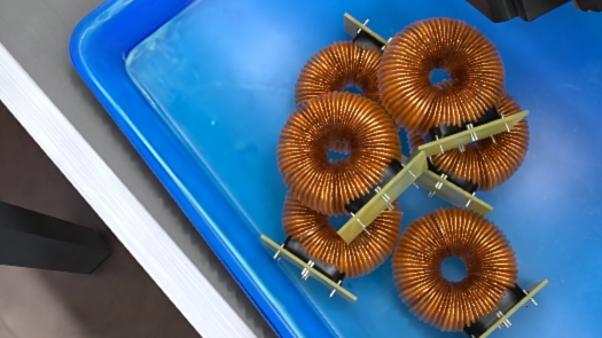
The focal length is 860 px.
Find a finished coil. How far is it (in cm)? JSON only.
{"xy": [475, 114], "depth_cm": 37.0}
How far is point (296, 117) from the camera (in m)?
0.383
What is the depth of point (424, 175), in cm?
39.6
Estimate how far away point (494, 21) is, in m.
0.319
